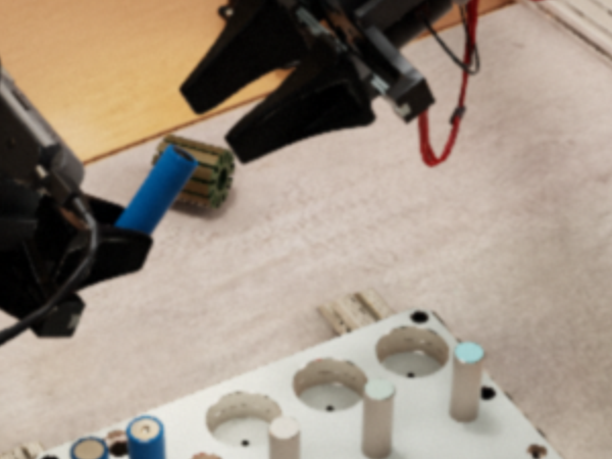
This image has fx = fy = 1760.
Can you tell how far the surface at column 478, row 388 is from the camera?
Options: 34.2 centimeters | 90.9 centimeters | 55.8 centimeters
90.9 centimeters
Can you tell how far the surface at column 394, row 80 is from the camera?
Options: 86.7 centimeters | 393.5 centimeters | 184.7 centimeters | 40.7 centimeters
86.7 centimeters
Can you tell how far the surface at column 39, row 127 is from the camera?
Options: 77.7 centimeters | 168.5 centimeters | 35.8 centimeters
77.7 centimeters
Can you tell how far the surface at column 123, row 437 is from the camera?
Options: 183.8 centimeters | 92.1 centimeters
92.1 centimeters
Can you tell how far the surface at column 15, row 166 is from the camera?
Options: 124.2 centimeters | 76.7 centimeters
76.7 centimeters
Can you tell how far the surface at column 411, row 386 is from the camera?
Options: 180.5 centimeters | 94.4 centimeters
94.4 centimeters
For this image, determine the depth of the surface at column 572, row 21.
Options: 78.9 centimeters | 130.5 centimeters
130.5 centimeters
